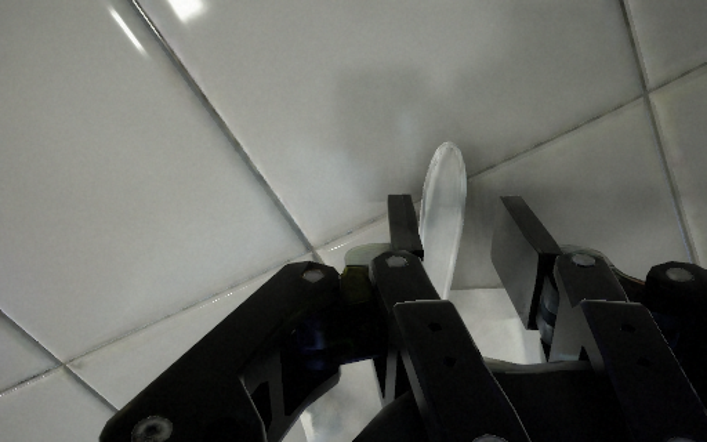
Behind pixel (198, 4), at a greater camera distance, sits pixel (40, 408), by three inches.
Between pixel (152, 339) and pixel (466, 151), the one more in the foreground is pixel (466, 151).
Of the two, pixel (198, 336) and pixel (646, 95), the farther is pixel (198, 336).
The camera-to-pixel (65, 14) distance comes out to six inches.
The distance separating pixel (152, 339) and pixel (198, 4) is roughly five inches.
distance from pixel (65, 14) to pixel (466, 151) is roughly five inches
